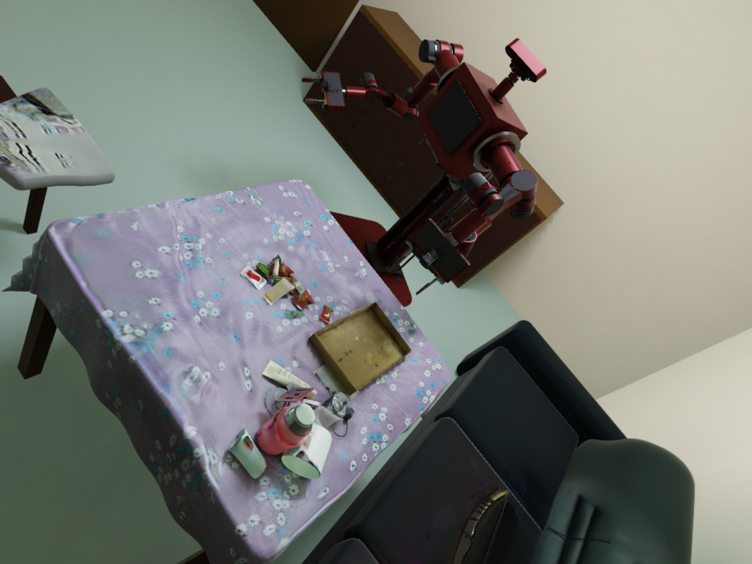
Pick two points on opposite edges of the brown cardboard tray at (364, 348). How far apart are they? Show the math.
Physical size ≈ 20.9 cm
Edge pixels: (340, 318), (381, 373)
Size in the image = √((381 − 340)² + (373 − 318)²) = 69 px
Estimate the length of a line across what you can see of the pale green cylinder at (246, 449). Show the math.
Physical size ≈ 10.0 cm
Edge pixels: (235, 437), (263, 469)
Size in the image = √((263 − 235)² + (469 − 437)²) = 43 px
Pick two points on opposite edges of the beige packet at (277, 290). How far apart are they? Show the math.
Physical size ≈ 8.8 cm
Edge pixels: (265, 300), (289, 282)
Size in the image = √((289 − 265)² + (300 − 282)²) = 30 px
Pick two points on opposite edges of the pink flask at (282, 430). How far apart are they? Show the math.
Physical size ≈ 8.7 cm
Edge pixels: (271, 417), (296, 446)
Size in the image = √((296 − 271)² + (446 − 417)²) = 38 px
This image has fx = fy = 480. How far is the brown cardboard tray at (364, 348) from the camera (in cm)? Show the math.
Distance = focal length × physical size ÷ size in the image = 480 × 20.9 ÷ 69 = 145.4 cm
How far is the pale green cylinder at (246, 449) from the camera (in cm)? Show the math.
Distance = focal length × physical size ÷ size in the image = 480 × 10.0 ÷ 43 = 111.6 cm
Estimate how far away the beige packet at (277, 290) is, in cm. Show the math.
Distance = focal length × physical size ÷ size in the image = 480 × 8.8 ÷ 30 = 140.8 cm
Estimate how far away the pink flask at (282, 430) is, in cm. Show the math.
Distance = focal length × physical size ÷ size in the image = 480 × 8.7 ÷ 38 = 109.9 cm
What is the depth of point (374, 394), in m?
1.424
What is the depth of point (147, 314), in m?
1.139
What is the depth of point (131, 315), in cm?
111.7
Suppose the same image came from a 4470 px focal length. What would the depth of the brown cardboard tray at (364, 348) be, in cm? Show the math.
Distance = focal length × physical size ÷ size in the image = 4470 × 20.9 ÷ 69 = 1354.0 cm
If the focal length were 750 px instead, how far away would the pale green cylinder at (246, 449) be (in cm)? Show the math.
Distance = focal length × physical size ÷ size in the image = 750 × 10.0 ÷ 43 = 174.4 cm
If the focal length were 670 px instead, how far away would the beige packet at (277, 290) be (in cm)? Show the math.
Distance = focal length × physical size ÷ size in the image = 670 × 8.8 ÷ 30 = 196.5 cm
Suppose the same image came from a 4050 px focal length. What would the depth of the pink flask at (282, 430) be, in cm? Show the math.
Distance = focal length × physical size ÷ size in the image = 4050 × 8.7 ÷ 38 = 927.2 cm
